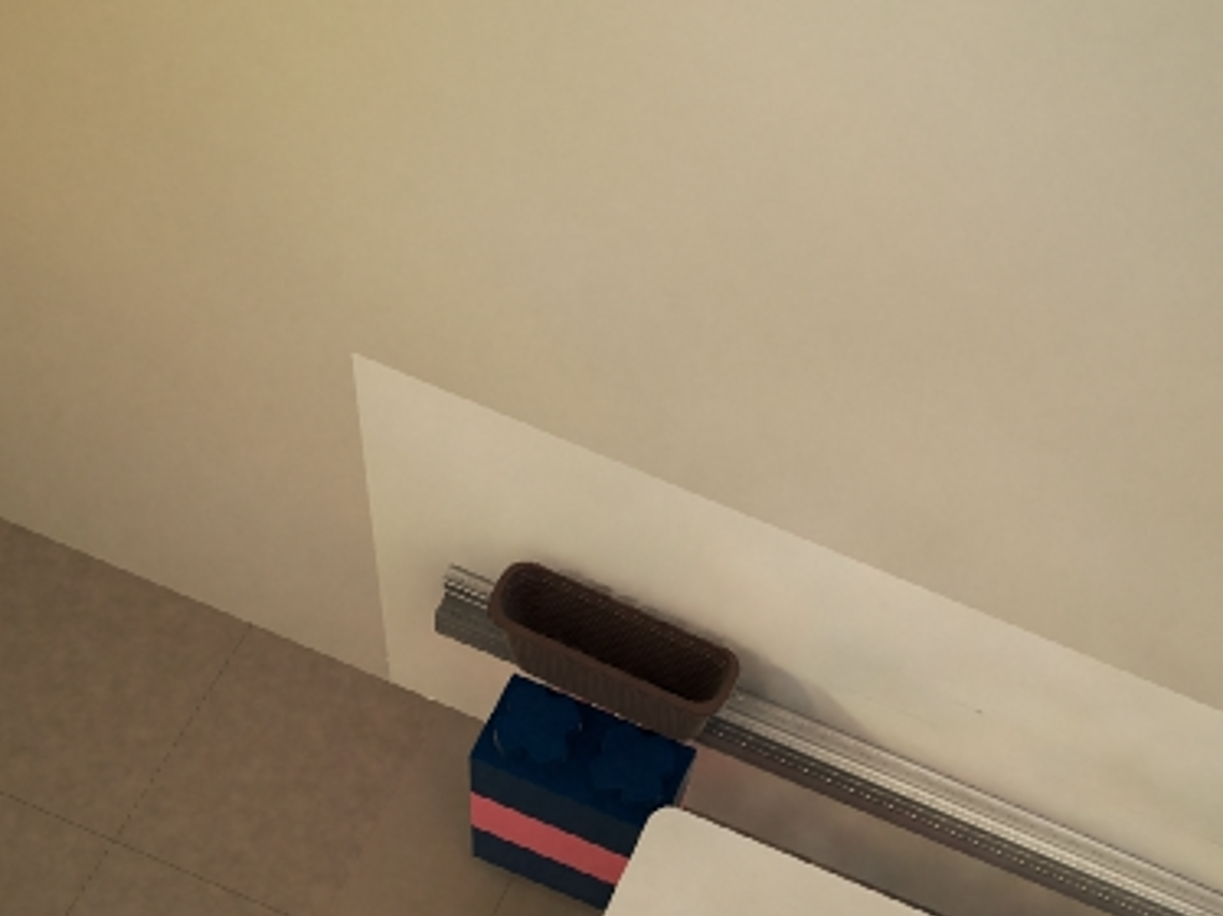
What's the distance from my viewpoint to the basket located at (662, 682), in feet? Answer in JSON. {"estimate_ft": 9.0}
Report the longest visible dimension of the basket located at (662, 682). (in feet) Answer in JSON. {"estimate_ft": 1.2}
